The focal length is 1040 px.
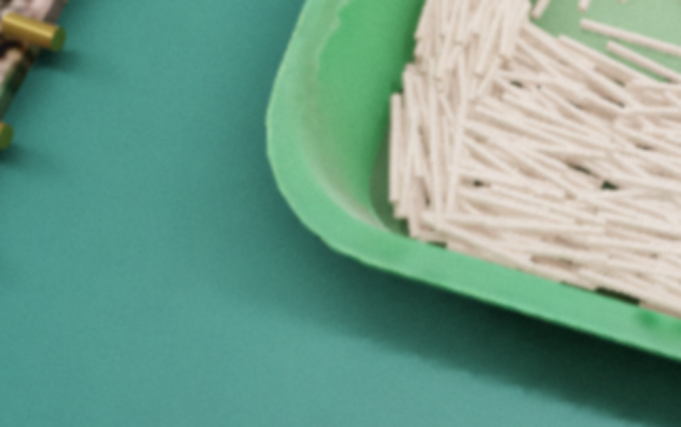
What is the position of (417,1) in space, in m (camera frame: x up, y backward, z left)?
(0.029, -0.143, -0.011)

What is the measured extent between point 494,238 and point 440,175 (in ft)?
0.04

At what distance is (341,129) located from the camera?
0.430ft

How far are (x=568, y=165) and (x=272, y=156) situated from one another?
0.04 m

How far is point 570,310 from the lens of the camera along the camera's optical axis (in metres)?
0.11

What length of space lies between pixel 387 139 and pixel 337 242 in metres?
0.03

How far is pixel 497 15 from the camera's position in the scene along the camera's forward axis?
13.8cm

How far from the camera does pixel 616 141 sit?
0.431 feet

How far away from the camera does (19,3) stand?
0.16 metres

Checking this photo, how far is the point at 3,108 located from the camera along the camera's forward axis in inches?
6.09

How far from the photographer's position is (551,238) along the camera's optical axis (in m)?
0.13

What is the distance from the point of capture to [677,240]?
0.415ft

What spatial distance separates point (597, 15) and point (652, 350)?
0.179 feet

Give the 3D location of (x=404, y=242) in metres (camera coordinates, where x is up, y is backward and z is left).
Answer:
(-0.003, -0.115, -0.007)

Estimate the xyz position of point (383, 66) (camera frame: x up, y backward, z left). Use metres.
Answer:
(0.019, -0.138, -0.006)

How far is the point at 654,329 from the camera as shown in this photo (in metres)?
0.11
